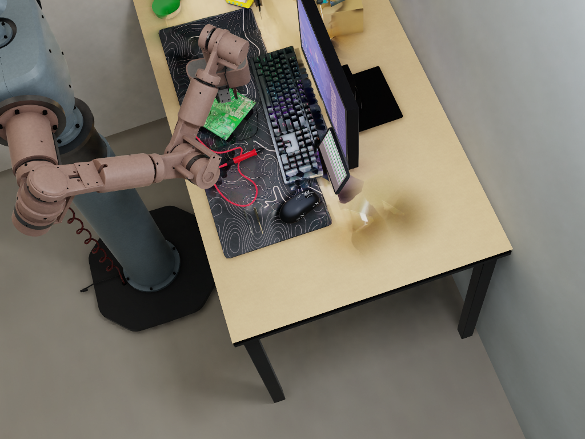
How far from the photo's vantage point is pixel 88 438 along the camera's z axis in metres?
2.63

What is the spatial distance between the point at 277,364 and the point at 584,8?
5.709ft

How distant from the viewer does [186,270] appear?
282.7 cm

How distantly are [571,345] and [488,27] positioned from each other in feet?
2.44

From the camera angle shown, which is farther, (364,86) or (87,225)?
(87,225)

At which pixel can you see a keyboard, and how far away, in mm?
[272,84], 2254 mm

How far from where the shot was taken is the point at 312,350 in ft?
8.81

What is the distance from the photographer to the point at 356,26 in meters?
2.31

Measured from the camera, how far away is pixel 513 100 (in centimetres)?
165.2

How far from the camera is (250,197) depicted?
2.12 metres

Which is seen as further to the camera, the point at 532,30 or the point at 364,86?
the point at 364,86

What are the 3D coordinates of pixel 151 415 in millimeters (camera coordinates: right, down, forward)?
(-477, 665, 2640)

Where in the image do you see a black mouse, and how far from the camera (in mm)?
[298, 210], 2050 mm

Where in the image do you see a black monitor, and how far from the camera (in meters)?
(347, 116), 1.870 meters

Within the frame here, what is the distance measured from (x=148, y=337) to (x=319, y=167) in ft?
3.40

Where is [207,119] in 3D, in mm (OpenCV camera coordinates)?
(-238, -280, 2189)

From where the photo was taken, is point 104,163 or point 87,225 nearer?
point 104,163

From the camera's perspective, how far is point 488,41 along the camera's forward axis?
1685 mm

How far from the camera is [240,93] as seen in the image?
7.484 feet

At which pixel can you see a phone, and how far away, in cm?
(331, 150), 208.4 cm

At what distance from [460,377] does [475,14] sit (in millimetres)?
1323
